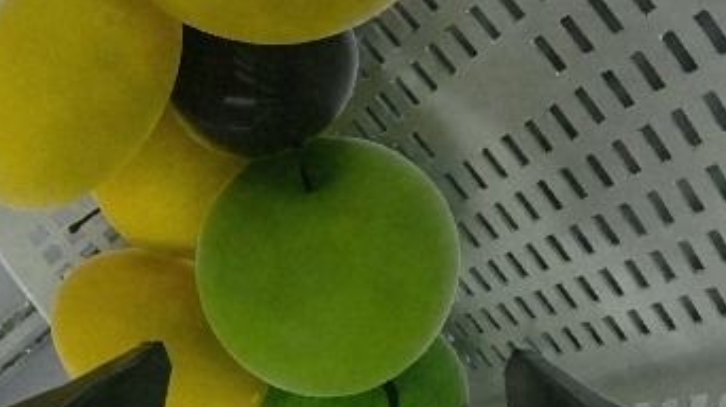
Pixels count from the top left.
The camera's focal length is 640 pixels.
* **the green fake apple grasp width:** 3 inches.
* **the long yellow fake fruit at (60, 126) depth from viewpoint:** 4 inches.
* **camera range to the white plastic basket at (699, 365):** 7 inches.
